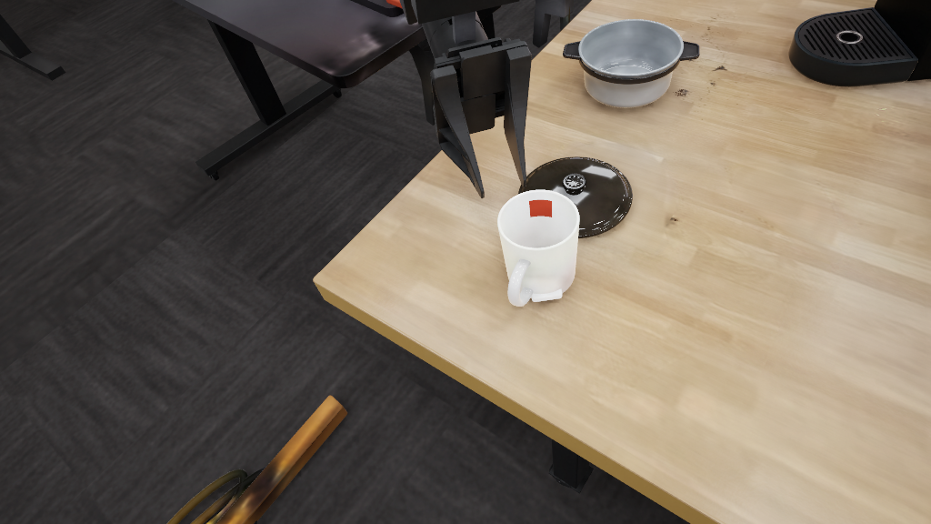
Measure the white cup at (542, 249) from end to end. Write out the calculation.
Actual size ≈ 10.4 cm
Edges: (533, 190), (550, 299)
Apparent size = √((550 - 533)² + (299 - 190)²) = 110 px
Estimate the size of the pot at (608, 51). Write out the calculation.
Actual size ≈ 12.8 cm
Edges: (586, 89), (673, 29)
Apparent size = √((673 - 586)² + (89 - 29)²) = 106 px
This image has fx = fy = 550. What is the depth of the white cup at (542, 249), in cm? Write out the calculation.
Distance = focal length · actual size / apparent size = 550 · 10.4 / 110 = 52.0 cm
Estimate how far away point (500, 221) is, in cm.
49.8
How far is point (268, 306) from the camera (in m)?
1.50
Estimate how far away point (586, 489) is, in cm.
109.2
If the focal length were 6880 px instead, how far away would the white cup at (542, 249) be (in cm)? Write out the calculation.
Distance = focal length · actual size / apparent size = 6880 · 10.4 / 110 = 650.5 cm
